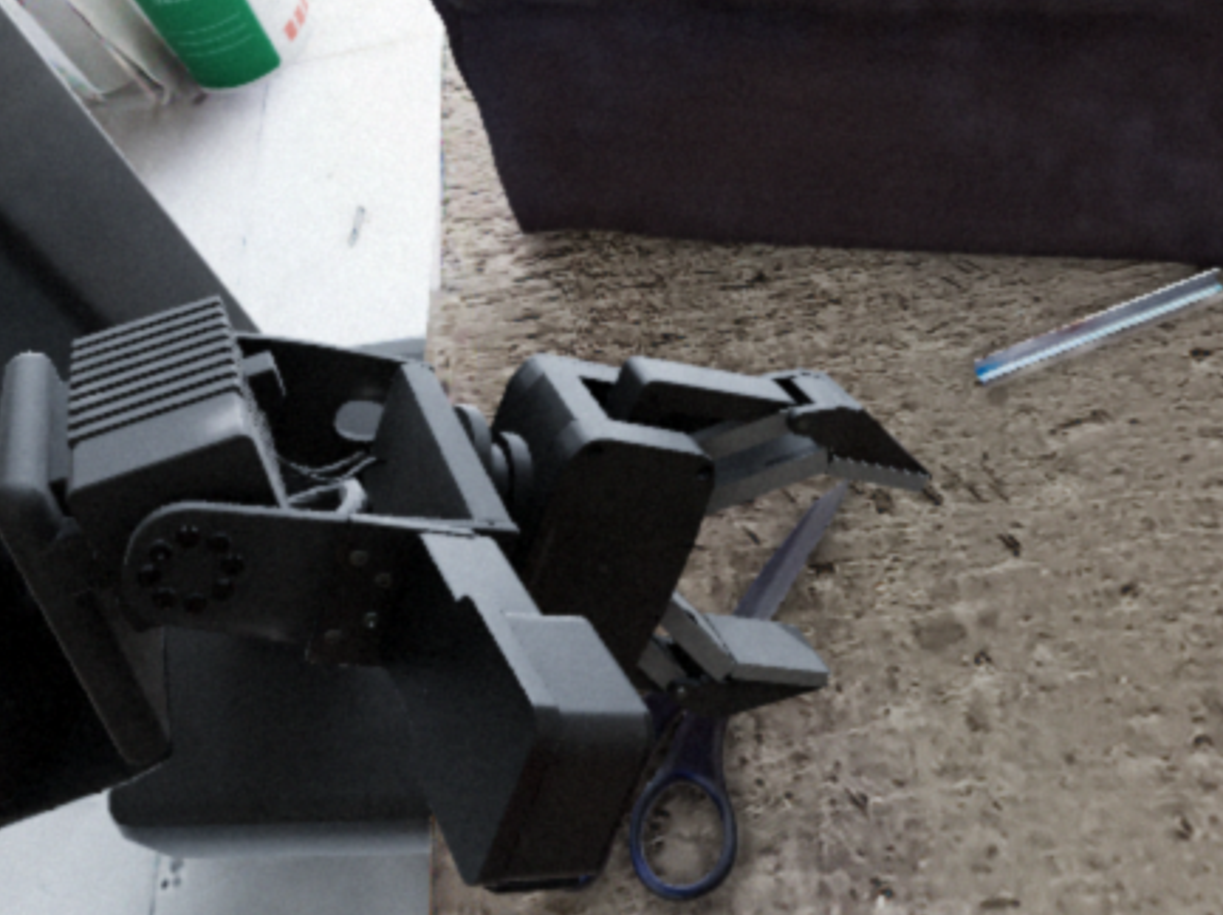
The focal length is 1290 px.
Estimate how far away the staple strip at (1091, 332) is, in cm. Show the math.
Real size ≈ 12.0 cm
Edges: (979, 375), (1219, 284)
Size in pixels = √((1219 - 979)² + (375 - 284)²) = 257 px
Depth = focal length · real size / size in pixels = 1290 · 12.0 / 257 = 60.2 cm
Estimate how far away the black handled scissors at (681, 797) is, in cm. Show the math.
Real size ≈ 3.9 cm
Edges: (638, 797), (731, 797)
Size in pixels = 731 - 638 = 93 px
Depth = focal length · real size / size in pixels = 1290 · 3.9 / 93 = 54.1 cm
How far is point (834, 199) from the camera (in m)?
0.646
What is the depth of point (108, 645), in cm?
31.2
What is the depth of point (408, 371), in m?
0.383
